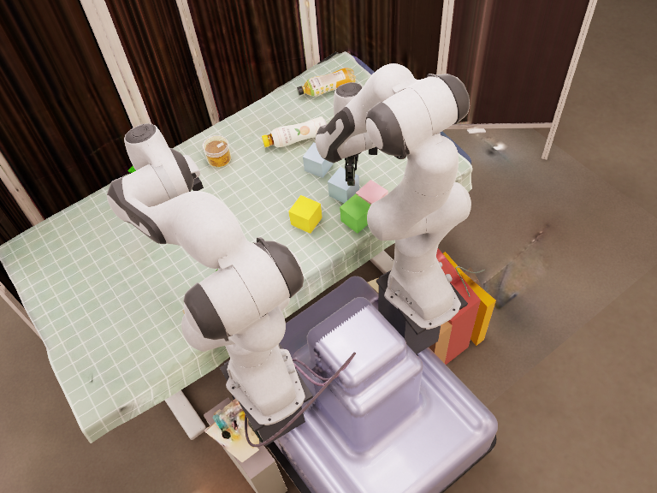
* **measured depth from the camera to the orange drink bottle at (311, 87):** 2.3 m
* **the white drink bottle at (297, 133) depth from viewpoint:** 2.2 m
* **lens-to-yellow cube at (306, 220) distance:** 2.0 m
